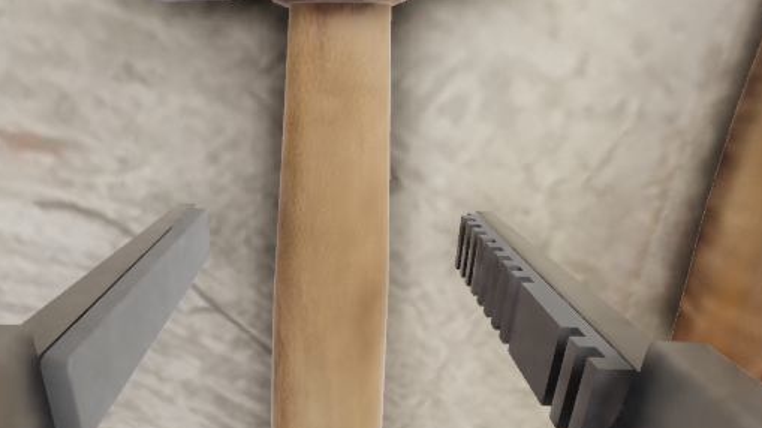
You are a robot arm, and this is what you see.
(1) Which way should I jog the tool to line it up with the point at (731, 262), left or right?
Solution: right
(2) Which way should I jog the tool to line it up with the point at (732, 145), left or right?
Solution: right
(3) Up-down offset from the TCP line to the point at (732, 145), per the wrist camera, in centimetres? Use signs: + is up.
Solution: 1.7
(4) Project the fingertip-to-point at (732, 145) vector onto the approach axis: how long is it, in centimetres?
Solution: 1.7
